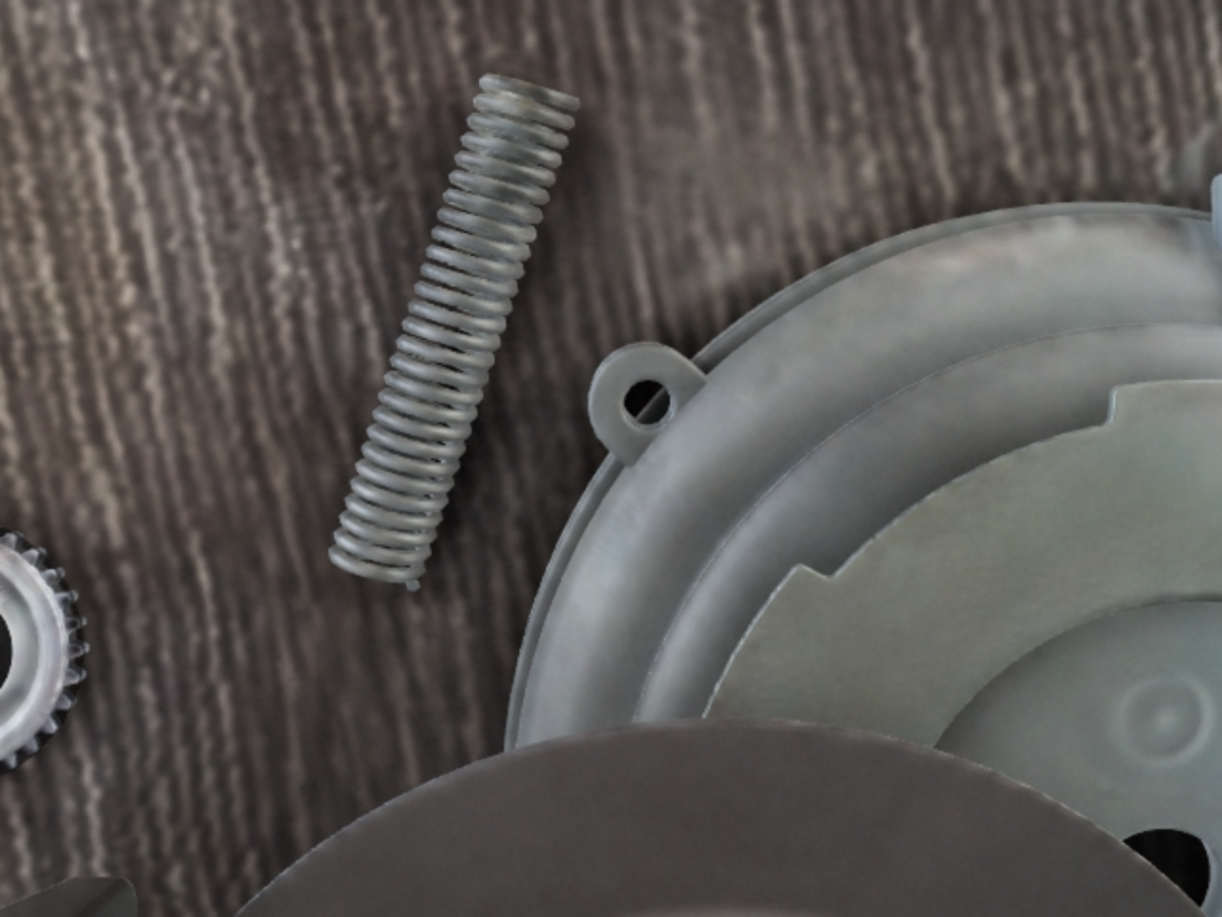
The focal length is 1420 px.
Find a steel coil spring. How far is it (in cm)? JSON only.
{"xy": [510, 193], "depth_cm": 16.6}
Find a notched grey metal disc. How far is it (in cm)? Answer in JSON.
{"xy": [984, 549], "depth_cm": 14.2}
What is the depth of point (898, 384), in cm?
15.9
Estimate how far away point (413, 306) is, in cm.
17.1
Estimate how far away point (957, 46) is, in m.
0.176
